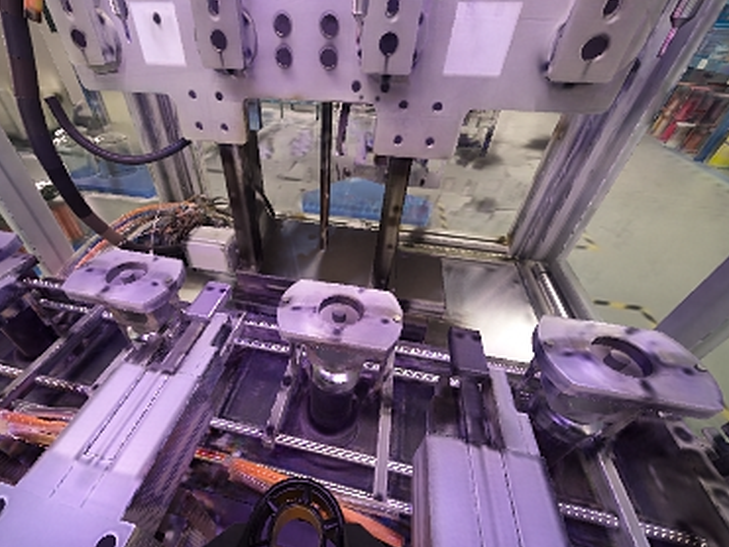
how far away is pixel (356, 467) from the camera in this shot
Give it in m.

About 0.27 m.

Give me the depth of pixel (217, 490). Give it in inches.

9 in or so.

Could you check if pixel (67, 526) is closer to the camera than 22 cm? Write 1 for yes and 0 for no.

1

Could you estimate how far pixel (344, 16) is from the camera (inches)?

11 in, roughly.

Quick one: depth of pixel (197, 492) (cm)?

Close to 21 cm.

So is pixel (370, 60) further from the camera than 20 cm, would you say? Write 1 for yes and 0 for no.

1

